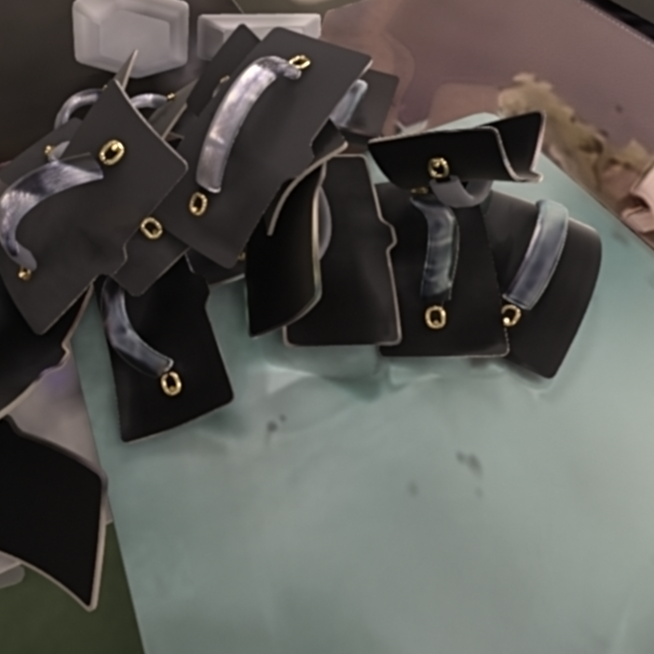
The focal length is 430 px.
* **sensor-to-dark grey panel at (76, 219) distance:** 37.4 cm
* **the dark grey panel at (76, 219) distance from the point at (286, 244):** 21.0 cm
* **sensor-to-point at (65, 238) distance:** 38.3 cm
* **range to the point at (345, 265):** 47.4 cm
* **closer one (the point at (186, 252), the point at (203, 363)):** The point at (203, 363)
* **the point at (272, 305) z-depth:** 41.9 cm
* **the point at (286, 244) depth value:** 42.0 cm
